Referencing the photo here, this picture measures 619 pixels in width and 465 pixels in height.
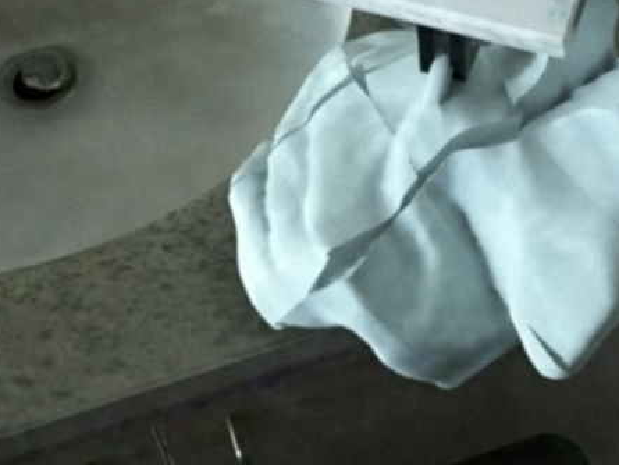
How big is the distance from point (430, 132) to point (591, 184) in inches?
2.90

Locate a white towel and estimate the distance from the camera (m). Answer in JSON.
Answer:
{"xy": [444, 272], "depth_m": 0.644}

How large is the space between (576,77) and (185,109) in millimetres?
435

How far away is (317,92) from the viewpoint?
0.76 metres

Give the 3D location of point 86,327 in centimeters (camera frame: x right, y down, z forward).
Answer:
(-11.4, 4.9, 72.2)

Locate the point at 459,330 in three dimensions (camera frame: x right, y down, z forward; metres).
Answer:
(0.071, 0.046, 0.665)

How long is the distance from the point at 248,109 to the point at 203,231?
236mm

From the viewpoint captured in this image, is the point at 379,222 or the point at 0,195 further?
the point at 0,195

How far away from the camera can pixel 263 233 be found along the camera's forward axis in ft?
2.22

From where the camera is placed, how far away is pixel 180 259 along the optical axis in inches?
29.23

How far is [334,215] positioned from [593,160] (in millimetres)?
118

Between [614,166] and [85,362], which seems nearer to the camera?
[614,166]

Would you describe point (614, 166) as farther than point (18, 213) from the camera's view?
No

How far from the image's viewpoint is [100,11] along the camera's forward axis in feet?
3.48

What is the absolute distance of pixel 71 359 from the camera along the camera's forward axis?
71.1cm

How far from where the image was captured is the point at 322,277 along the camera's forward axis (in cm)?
65.2

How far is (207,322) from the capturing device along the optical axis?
71.7cm

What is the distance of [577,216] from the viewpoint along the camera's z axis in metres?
0.60
